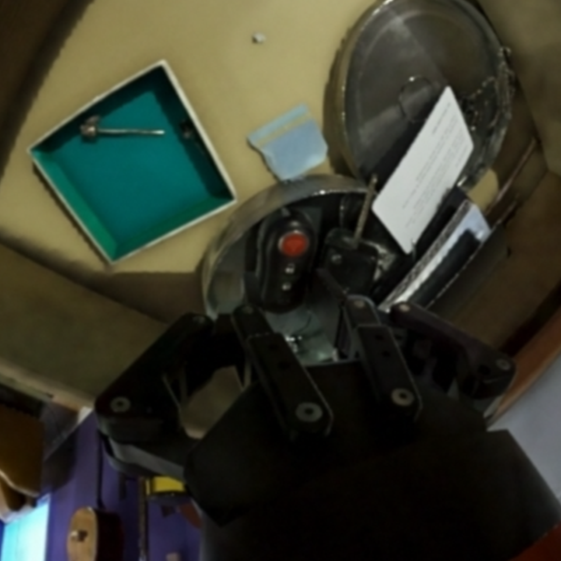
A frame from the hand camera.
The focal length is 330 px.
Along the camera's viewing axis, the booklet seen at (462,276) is 6.6 inches out.
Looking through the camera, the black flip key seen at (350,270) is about 7.0 inches away.
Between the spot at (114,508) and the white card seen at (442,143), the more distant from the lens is the spot at (114,508).
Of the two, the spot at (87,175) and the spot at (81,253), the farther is the spot at (81,253).
